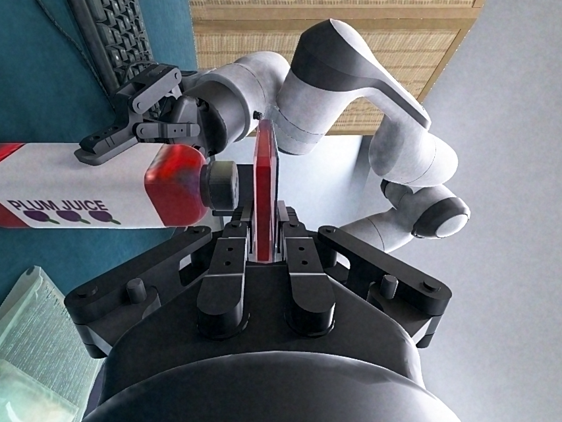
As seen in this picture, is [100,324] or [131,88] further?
[131,88]

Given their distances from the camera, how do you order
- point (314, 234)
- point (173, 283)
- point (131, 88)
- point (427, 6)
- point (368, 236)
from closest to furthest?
point (173, 283) < point (314, 234) < point (131, 88) < point (368, 236) < point (427, 6)

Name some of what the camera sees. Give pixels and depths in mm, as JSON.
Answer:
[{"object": "black keyboard cable", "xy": [93, 72], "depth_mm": 263}, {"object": "juice bottle", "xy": [36, 188], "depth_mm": 143}]

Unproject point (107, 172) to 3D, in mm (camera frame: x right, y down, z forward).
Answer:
(-121, -27, 147)

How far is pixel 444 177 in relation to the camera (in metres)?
0.452

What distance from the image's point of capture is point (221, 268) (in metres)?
0.075

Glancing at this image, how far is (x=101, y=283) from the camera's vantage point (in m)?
0.072

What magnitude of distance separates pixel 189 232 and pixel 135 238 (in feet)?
1.071

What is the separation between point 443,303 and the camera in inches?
2.89

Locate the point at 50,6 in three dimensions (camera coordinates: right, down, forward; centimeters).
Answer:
(-23.5, -20.8, 21.3)

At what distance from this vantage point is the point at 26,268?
0.191 meters

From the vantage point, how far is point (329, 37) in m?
0.243

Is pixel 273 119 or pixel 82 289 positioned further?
pixel 273 119

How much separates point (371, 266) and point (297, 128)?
0.268 m

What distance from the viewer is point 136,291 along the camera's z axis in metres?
0.072

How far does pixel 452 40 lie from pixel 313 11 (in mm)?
551

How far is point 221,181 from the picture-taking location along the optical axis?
0.165 m

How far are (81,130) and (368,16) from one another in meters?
0.948
